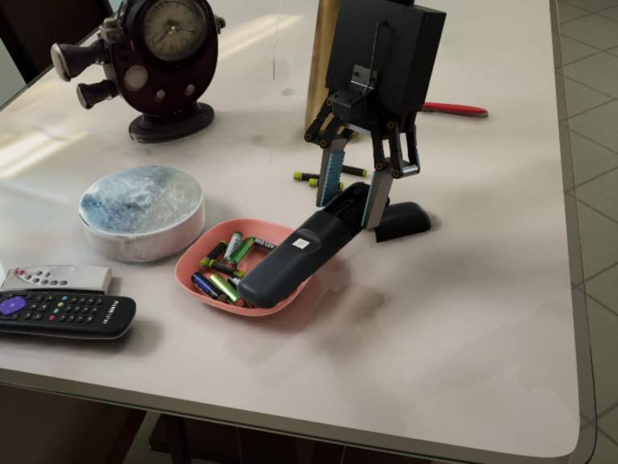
### Report the depth value at the black remote control at (339, 224). In centimetres, please. No need to be exact.
72

### Please estimate how far the black remote control at (339, 224) lies from the red handled knife at (484, 113). In centimetres, please. No need to be exact.
43

### Range to the red handled knife at (484, 113)? In centimetres, please. No need to be exact.
105

### How far from the camera would you say pixel (113, 437) is? In centimetres, please. No need to be exact.
104

### What's the difference between how far the black battery cover at (406, 225) is and how far pixel (407, 105) is from the camera? In centimetres, please. No need to be exact.
16

### Check whether the distance from the camera to pixel (170, 186) is below 40 cm.
no

